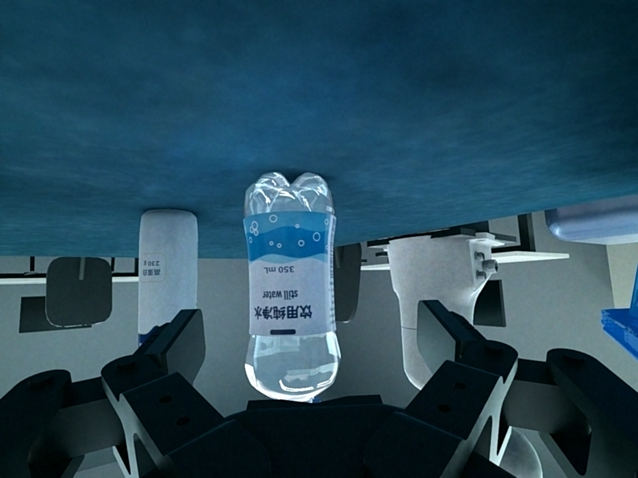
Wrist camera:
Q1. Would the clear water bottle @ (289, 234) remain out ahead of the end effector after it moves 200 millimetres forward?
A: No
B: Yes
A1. A

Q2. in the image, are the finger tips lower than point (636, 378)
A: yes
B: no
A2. B

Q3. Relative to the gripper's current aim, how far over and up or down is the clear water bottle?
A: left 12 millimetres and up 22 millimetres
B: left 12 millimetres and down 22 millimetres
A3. A

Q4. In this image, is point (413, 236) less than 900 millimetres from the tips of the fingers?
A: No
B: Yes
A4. B

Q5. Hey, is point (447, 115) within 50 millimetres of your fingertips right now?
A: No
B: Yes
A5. A

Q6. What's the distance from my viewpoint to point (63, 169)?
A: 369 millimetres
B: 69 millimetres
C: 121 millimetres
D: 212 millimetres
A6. D

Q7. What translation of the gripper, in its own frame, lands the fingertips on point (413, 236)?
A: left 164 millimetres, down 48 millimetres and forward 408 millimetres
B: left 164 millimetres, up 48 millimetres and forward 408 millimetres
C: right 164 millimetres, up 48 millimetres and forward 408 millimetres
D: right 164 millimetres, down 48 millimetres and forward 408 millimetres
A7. D

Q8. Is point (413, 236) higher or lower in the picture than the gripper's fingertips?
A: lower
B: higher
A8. B

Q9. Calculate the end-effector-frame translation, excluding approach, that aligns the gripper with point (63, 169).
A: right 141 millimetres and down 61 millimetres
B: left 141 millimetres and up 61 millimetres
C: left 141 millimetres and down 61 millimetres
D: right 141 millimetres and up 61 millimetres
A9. B

